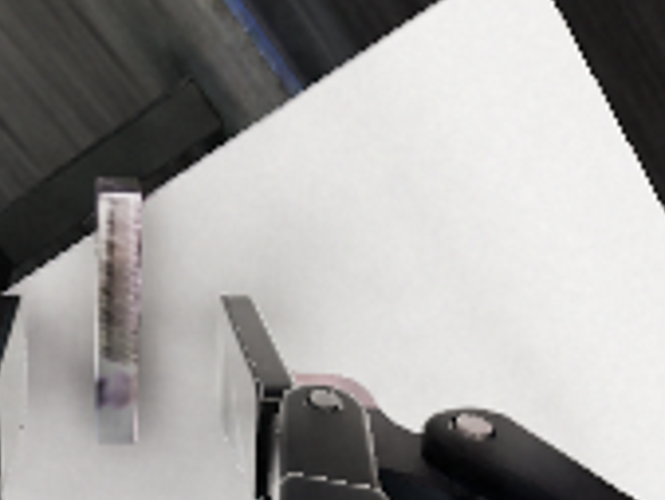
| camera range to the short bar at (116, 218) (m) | 0.13 |
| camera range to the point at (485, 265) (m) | 0.17 |
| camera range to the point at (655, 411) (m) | 0.20 |
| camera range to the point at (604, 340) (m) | 0.19 |
